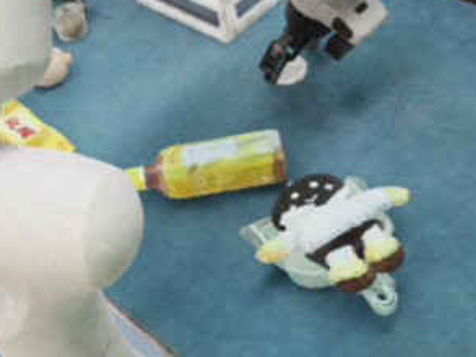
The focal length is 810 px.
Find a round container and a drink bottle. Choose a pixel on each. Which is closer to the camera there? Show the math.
Round container: pixel (75, 21), depth ≈ 132.2 cm
Drink bottle: pixel (194, 176), depth ≈ 103.1 cm
Depths: 103.1 < 132.2
Closer: drink bottle
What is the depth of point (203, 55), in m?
1.268
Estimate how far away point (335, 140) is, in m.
1.100
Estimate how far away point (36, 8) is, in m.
0.580
